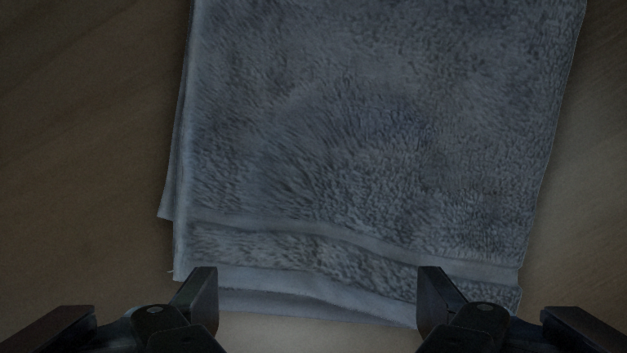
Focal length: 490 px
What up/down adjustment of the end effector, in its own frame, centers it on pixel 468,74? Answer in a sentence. It's 0.080 metres up.
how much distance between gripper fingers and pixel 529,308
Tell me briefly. Estimated at 0.139 metres.
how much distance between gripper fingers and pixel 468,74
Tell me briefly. Estimated at 0.119 metres.
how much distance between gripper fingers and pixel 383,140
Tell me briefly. Estimated at 0.076 metres.
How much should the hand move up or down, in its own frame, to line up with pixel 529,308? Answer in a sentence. Move the gripper 0.038 metres down.
